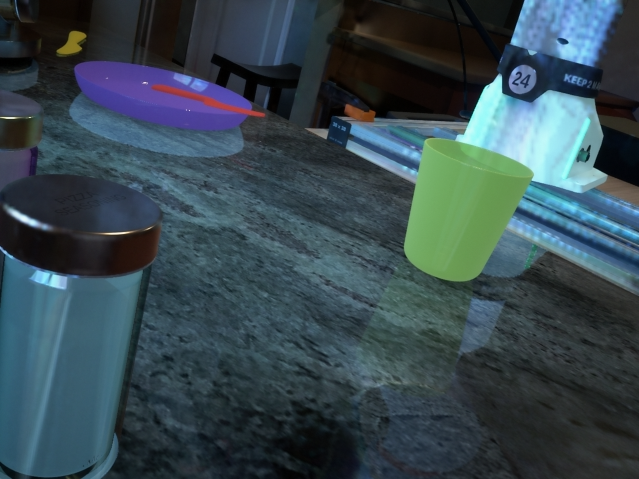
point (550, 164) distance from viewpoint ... 0.779 m
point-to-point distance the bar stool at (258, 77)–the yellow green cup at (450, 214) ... 2.369 m
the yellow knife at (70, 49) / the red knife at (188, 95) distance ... 0.241 m
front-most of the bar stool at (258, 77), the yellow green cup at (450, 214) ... The yellow green cup
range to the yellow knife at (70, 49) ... 0.851 m
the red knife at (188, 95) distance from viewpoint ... 0.717 m
